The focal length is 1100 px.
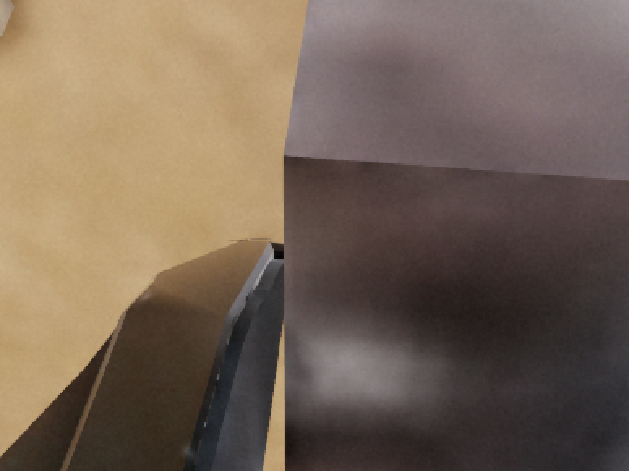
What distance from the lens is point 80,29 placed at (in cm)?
17.4

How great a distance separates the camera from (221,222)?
20.0cm

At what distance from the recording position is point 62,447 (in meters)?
0.07

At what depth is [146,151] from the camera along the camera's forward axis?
0.19 meters

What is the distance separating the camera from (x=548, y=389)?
0.283 ft

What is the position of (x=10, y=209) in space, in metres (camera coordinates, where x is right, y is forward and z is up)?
(-0.052, 0.199, 0.005)

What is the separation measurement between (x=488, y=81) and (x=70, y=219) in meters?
0.13

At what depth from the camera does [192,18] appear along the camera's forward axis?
172 millimetres

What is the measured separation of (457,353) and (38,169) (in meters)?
0.12

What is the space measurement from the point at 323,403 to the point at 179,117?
0.338ft

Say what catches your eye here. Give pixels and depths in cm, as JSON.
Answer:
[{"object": "grey block", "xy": [461, 322], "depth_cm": 8.1}]

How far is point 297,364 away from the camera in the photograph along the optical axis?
0.09 meters

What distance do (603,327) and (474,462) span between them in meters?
0.02

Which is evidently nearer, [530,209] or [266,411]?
[530,209]

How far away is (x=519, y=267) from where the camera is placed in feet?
0.25

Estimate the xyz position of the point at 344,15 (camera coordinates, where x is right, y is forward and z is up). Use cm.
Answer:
(0.2, 8.3, 1.7)
